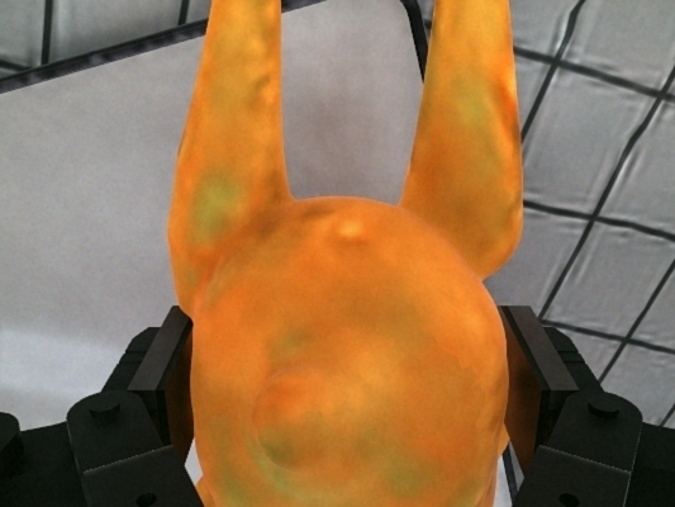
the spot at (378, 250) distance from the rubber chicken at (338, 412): 1.2 inches
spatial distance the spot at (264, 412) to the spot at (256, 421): 0.1 inches
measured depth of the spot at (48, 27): 8.0 inches
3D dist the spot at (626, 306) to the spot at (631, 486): 6.6 inches
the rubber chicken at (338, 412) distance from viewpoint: 4.0 inches
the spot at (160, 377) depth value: 4.8 inches
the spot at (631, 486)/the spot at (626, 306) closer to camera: the spot at (631, 486)
